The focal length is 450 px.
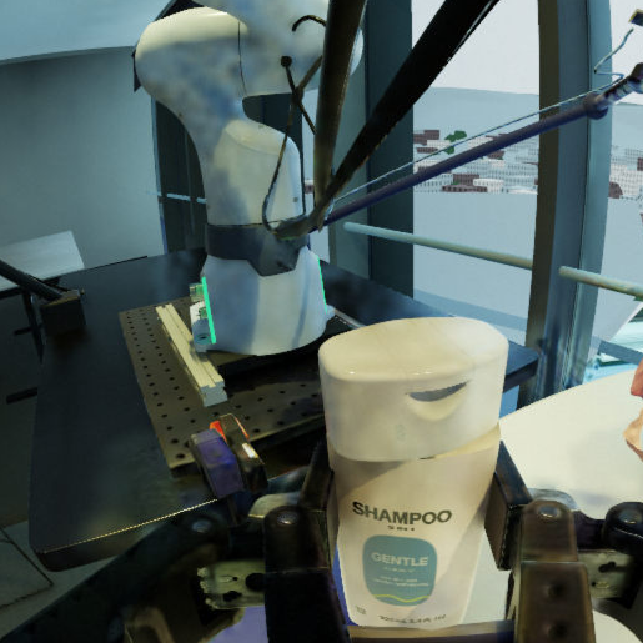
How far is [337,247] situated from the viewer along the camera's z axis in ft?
6.190

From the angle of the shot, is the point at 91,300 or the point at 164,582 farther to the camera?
the point at 91,300

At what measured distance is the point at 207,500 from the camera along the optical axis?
0.354m

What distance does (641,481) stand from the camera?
214mm

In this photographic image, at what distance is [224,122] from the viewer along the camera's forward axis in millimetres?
417

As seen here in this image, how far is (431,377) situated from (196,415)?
0.399 metres

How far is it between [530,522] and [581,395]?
28.0 cm

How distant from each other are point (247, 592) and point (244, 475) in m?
0.260

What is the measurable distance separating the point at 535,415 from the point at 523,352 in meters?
0.275

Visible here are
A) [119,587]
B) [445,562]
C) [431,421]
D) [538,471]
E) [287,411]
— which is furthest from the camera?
[287,411]

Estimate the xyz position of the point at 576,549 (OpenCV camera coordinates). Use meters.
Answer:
(0.047, 0.045, 0.070)

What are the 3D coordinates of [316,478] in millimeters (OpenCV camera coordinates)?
(-2, 40, 112)

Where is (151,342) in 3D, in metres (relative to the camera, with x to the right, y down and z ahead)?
(-0.245, 0.032, 0.624)

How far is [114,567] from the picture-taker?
72 millimetres

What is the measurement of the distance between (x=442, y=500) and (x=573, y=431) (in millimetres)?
220

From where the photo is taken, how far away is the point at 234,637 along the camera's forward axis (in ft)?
0.534

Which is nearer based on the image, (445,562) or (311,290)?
(445,562)

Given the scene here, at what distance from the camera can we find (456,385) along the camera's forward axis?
9.7 cm

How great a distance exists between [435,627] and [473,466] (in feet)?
0.268

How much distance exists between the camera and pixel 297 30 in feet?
1.192

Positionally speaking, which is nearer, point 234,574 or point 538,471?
point 234,574

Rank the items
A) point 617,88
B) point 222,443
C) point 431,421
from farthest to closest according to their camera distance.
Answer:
point 617,88
point 222,443
point 431,421

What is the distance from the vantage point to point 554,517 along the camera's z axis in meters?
0.081
